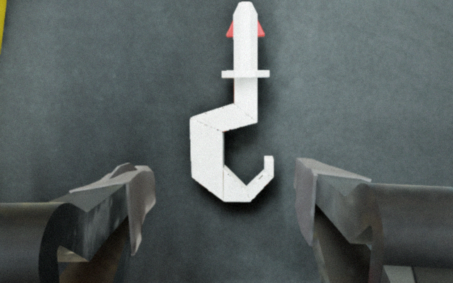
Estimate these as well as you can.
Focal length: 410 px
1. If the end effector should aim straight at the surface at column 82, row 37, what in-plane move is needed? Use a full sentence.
In the wrist camera view, aligning the jaws with the surface at column 82, row 37 takes a move of 6 centimetres to the left and 5 centimetres up.
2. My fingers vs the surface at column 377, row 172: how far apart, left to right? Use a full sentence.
With respect to the gripper tips, the lateral displacement of the surface at column 377, row 172 is 7 centimetres to the right.
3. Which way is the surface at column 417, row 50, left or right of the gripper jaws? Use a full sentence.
Relative to the gripper, the surface at column 417, row 50 is on the right.
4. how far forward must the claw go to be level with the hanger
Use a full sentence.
Ignoring sideways offset, the hanger is ahead of the fingertips along the approach axis by 3 centimetres.
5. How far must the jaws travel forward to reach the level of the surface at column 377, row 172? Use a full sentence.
Counting only the direction the gripper points, the surface at column 377, row 172 is ahead of the jaw tips by 3 centimetres.
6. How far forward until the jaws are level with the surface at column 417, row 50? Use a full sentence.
In the pointing direction, the distance still to close between the jaws and the surface at column 417, row 50 is 5 centimetres.
